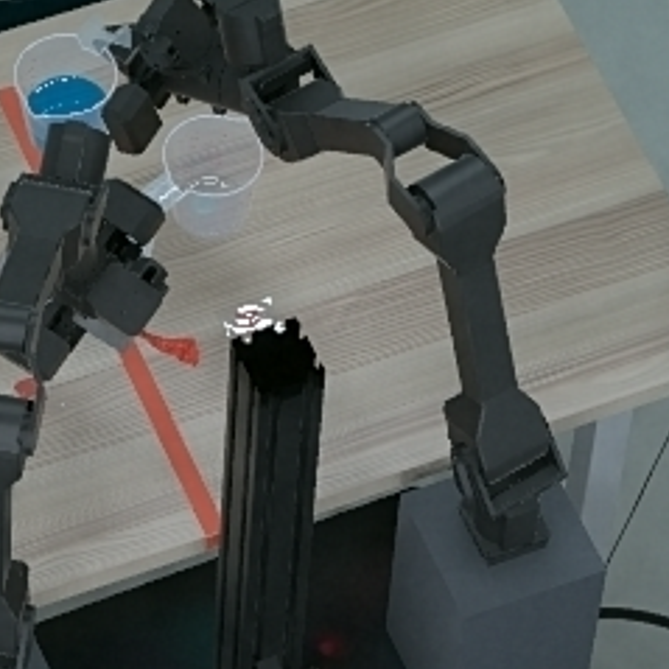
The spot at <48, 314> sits 440 cm from the camera.
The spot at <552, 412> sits 457 cm from the camera.
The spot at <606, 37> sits 576 cm from the camera.
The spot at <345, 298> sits 463 cm from the camera.
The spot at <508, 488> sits 441 cm from the camera.
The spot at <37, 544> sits 446 cm from the camera.
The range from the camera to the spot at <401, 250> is 467 cm.
